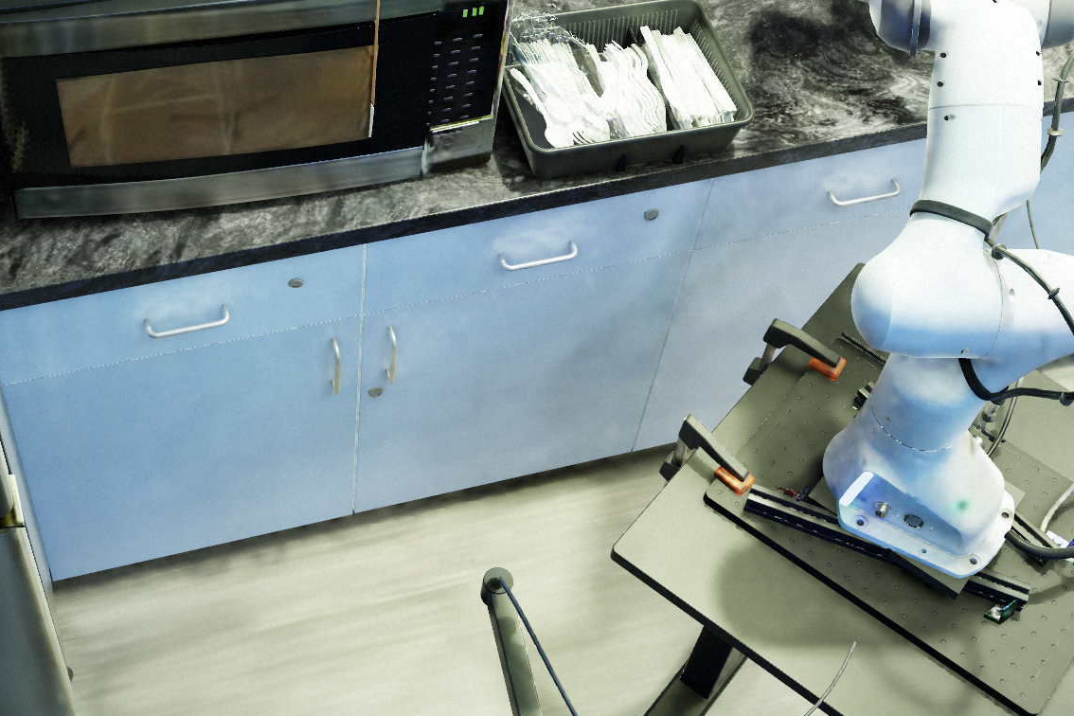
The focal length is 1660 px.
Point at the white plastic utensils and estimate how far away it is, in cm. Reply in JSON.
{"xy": [548, 67], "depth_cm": 217.0}
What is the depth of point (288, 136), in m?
1.996
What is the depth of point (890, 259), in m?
1.642
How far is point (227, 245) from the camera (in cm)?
205.1
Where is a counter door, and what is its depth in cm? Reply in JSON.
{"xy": [241, 443], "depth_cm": 242.7}
